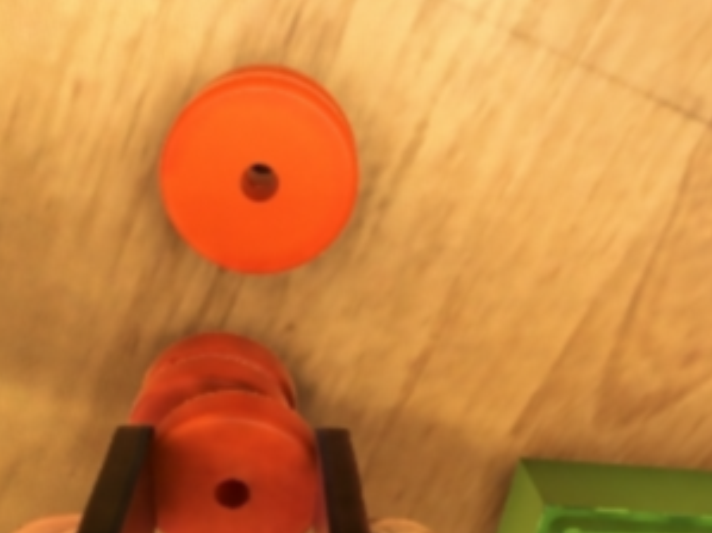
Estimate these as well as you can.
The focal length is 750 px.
To fit around the red token at x=210, y=215, the fingers should spread four centimetres.
